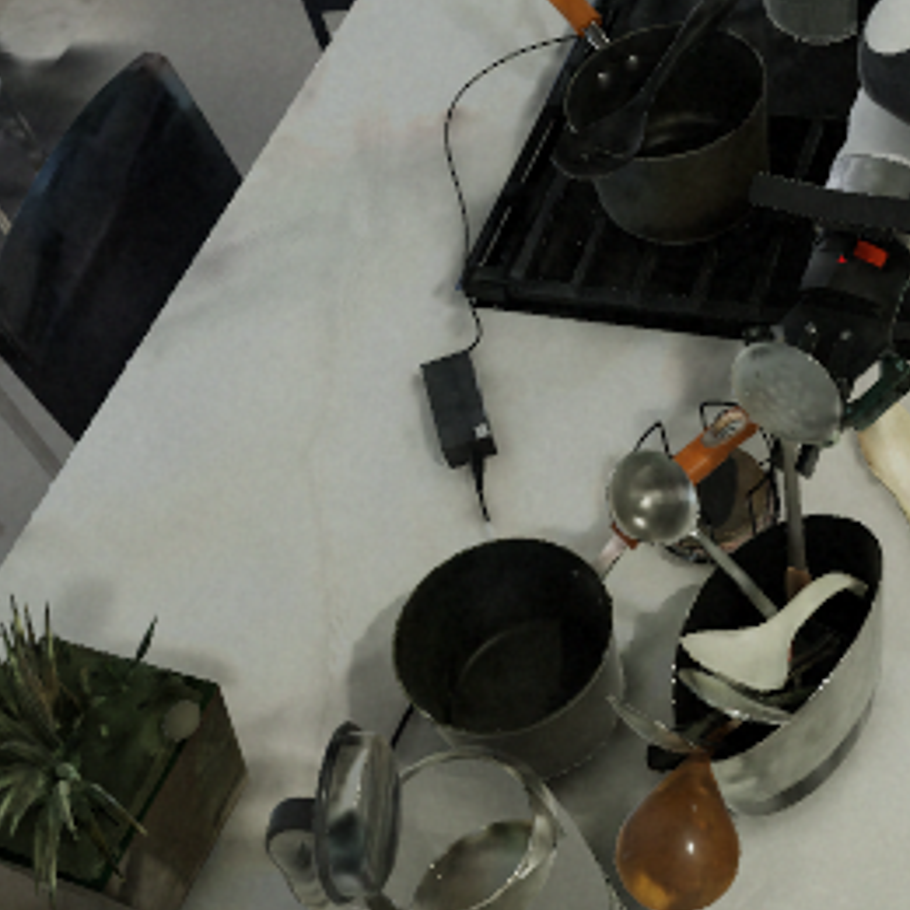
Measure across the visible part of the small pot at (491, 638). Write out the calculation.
True size ≈ 17.5 cm
Edges: (396, 630), (618, 655)
Apparent size = √((618 − 396)² + (655 − 630)²) = 223 px
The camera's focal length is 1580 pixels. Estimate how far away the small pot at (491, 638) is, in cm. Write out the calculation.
Depth = focal length × true size ÷ apparent size = 1580 × 17.5 ÷ 223 = 124.0 cm
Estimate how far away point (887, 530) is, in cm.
132.4
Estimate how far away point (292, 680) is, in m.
1.333
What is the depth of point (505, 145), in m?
1.704
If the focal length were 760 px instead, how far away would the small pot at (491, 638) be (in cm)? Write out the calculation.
Depth = focal length × true size ÷ apparent size = 760 × 17.5 ÷ 223 = 59.6 cm
